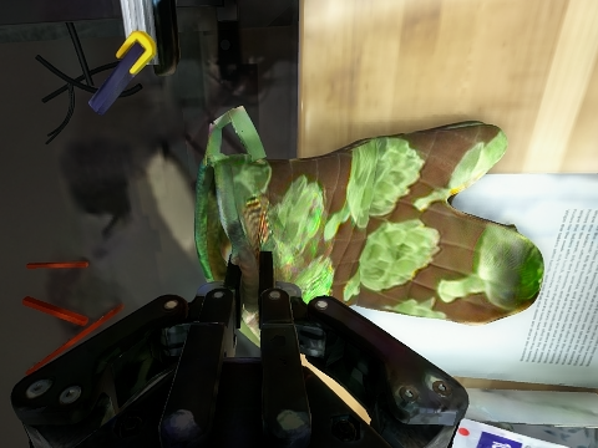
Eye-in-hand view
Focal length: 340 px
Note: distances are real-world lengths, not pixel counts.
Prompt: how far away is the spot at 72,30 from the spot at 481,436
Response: 638 mm.

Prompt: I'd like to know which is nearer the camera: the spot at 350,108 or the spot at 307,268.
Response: The spot at 307,268.

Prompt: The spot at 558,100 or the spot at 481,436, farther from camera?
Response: The spot at 481,436.

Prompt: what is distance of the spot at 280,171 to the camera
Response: 194 mm.

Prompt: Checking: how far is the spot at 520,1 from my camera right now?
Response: 247 mm.

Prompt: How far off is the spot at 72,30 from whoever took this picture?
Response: 402 mm.

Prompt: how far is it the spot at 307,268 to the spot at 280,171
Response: 79 mm.

